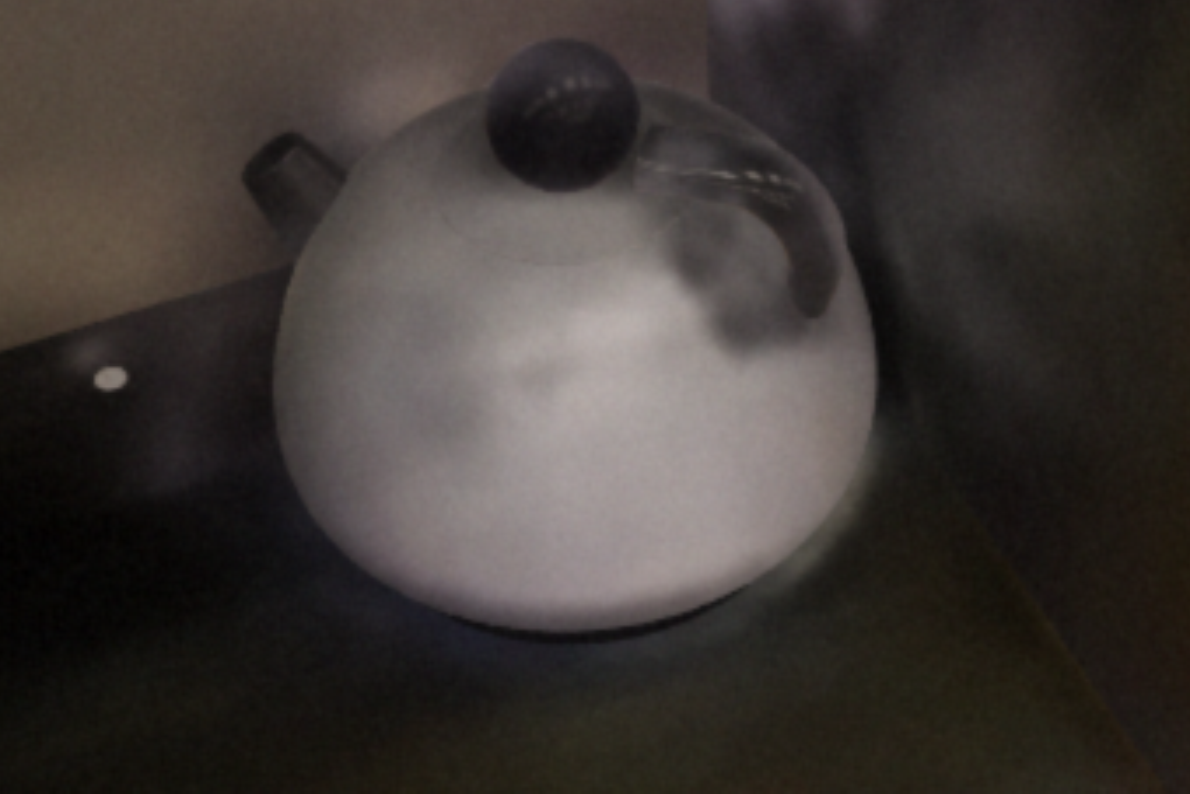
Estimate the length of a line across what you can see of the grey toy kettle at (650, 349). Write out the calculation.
Real size ≈ 12.8 cm
Opposite edges: (273, 401), (870, 319)
Size in the image = √((870 - 273)² + (401 - 319)²) = 603 px
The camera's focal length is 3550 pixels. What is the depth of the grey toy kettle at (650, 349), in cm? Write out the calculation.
Depth = focal length × real size / size in the image = 3550 × 12.8 / 603 = 75.4 cm
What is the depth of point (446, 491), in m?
0.72
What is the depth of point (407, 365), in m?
0.72
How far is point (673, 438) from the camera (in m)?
0.72
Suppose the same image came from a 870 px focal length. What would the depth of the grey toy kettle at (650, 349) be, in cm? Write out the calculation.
Depth = focal length × real size / size in the image = 870 × 12.8 / 603 = 18.5 cm
